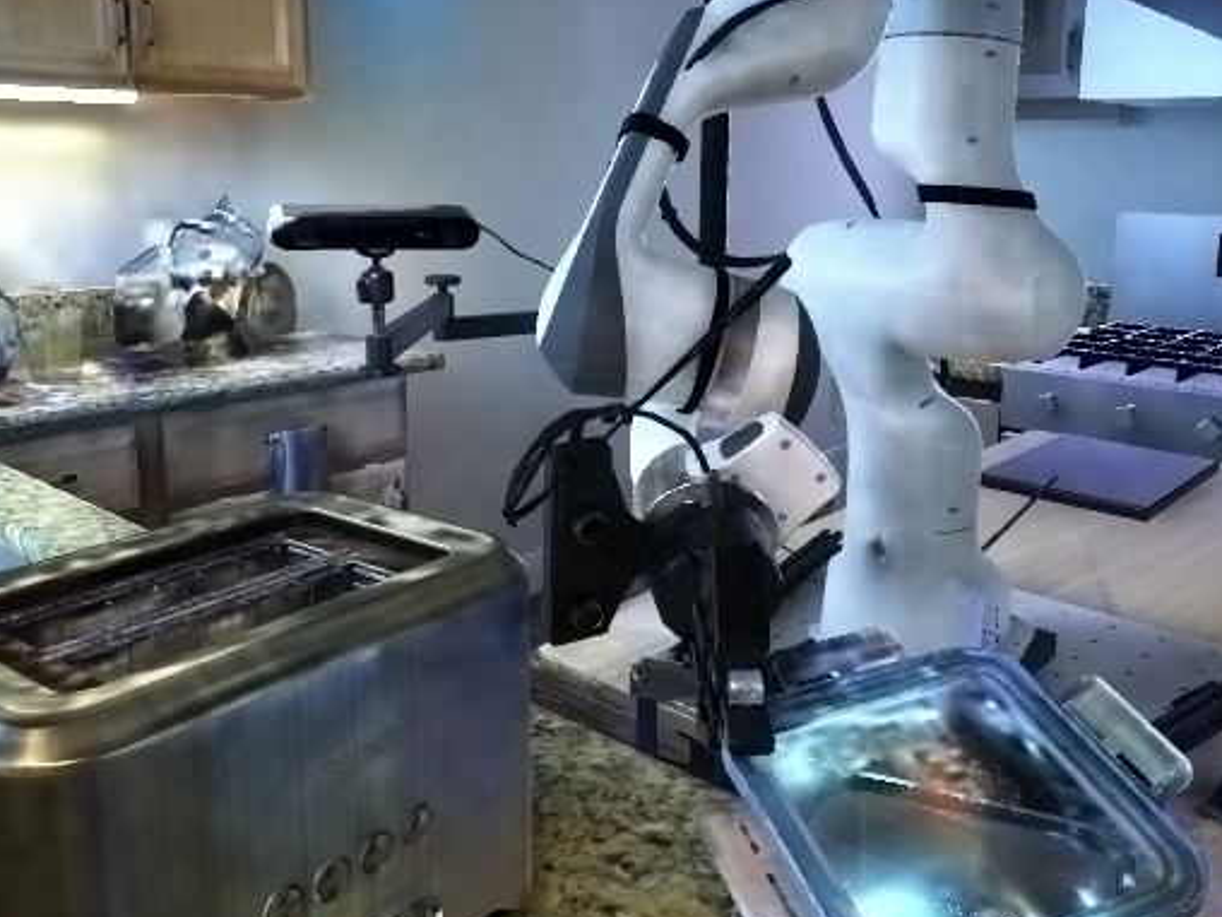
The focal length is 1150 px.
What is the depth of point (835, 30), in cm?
72.2
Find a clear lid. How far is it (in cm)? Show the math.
Pixel: (1037, 865)
Opposite edges: (736, 786), (1204, 893)
Apparent span = √((1204 - 736)² + (893 - 786)²) = 480 px
Real span ≈ 19.7 cm
Distance = focal length · real span / apparent span = 1150 · 19.7 / 480 = 47.2 cm
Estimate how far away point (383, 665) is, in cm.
47.9
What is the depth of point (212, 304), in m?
2.02
